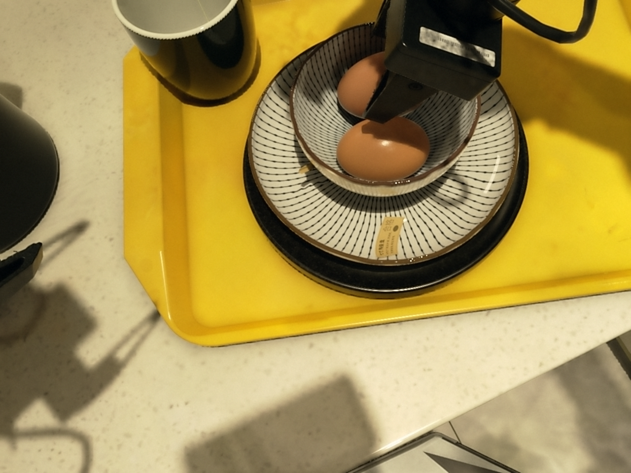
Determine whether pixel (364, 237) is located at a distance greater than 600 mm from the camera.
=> No.
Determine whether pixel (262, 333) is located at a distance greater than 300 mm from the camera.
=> Yes.
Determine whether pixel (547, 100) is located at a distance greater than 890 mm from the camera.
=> No.
